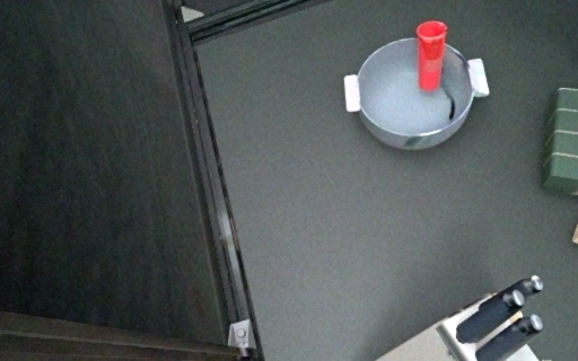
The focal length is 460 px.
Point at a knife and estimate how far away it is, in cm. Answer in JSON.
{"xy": [501, 308], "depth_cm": 26.8}
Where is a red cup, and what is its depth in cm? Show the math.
Position in the image: (429, 32)
Endpoints: (431, 21), (431, 89)
Span in the image = 89 - 21 = 68 px
Physical span ≈ 7.2 cm
Depth = focal length · physical span / span in the image = 460 · 7.2 / 68 = 48.7 cm
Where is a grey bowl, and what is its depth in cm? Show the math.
Position in the image: (394, 89)
Endpoints: (377, 49), (459, 128)
Span in the image = √((459 - 377)² + (128 - 49)²) = 114 px
Physical span ≈ 12.3 cm
Depth = focal length · physical span / span in the image = 460 · 12.3 / 114 = 49.6 cm
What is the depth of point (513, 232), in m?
0.449
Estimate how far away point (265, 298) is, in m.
0.472
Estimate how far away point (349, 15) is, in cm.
58.8
